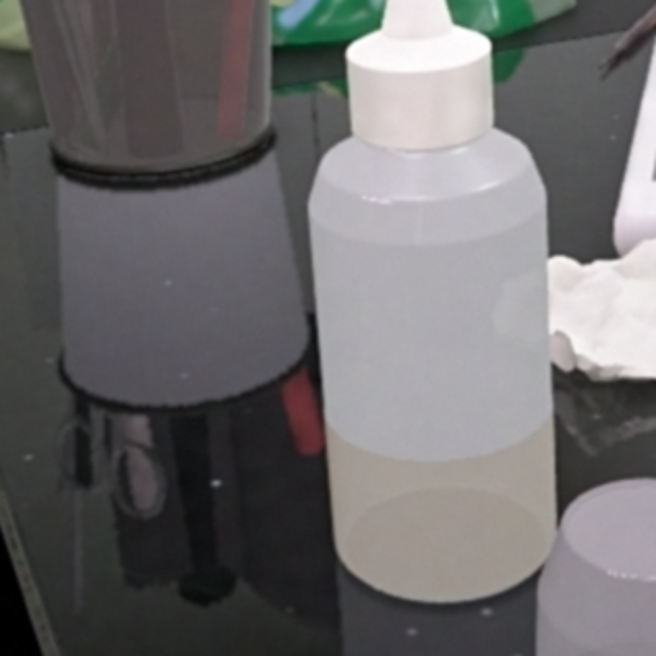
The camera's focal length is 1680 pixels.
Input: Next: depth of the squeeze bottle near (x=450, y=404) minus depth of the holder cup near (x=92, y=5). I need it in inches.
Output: -7.5
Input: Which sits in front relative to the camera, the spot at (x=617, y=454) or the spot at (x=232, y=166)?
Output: spot at (x=617, y=454)
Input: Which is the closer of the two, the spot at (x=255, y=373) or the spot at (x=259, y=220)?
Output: spot at (x=255, y=373)
